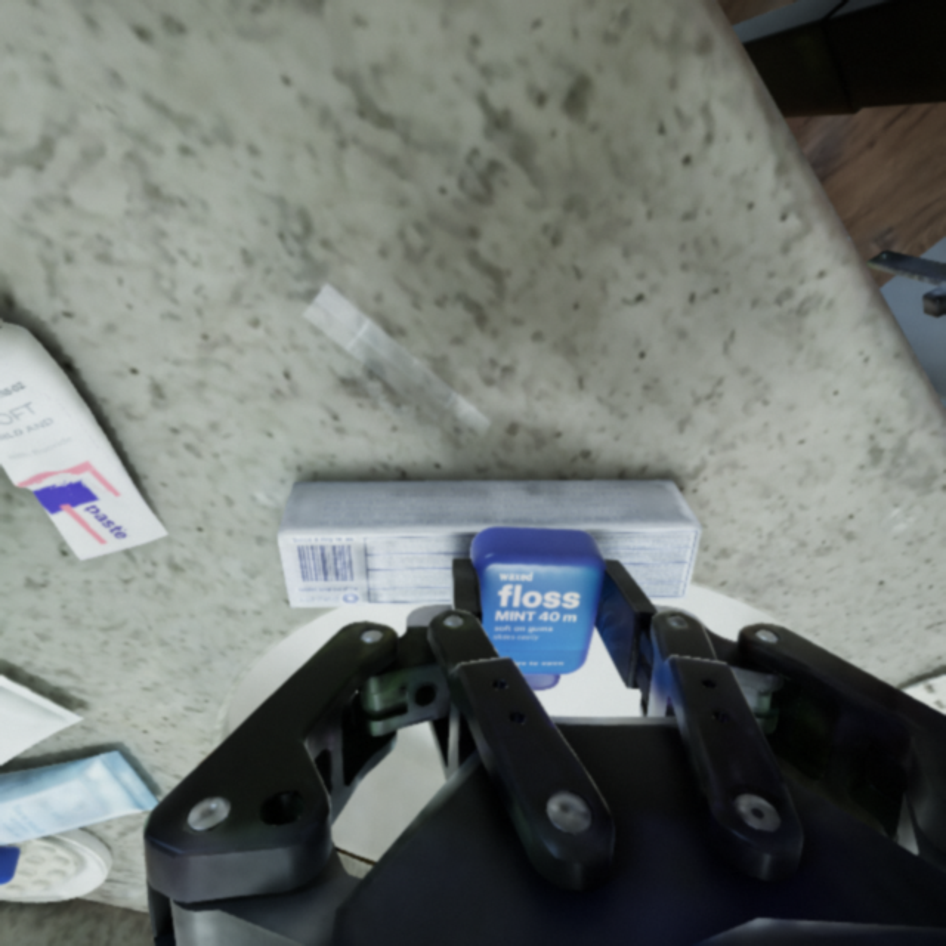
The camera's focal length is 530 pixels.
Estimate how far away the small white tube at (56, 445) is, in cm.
17.1
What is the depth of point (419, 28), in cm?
12.8
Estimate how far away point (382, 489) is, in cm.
19.1
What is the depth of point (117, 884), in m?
0.346
